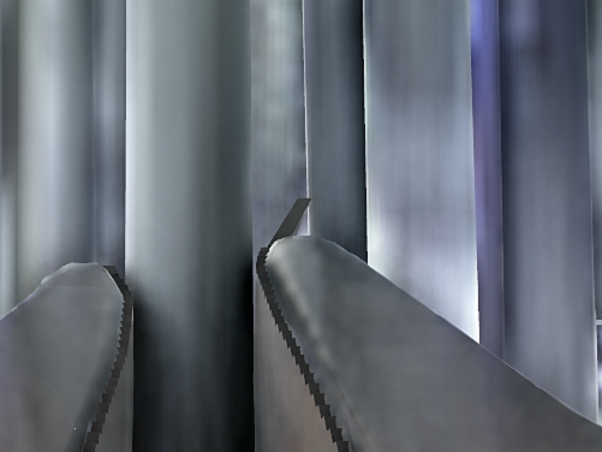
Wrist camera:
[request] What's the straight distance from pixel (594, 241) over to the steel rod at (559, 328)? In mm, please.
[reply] 7
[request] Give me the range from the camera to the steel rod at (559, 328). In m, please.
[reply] 0.097
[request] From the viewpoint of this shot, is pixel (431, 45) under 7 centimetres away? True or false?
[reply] False
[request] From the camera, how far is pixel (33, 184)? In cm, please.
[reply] 9.3
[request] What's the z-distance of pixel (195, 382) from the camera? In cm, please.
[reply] 7.3
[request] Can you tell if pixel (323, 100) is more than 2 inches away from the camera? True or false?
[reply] True
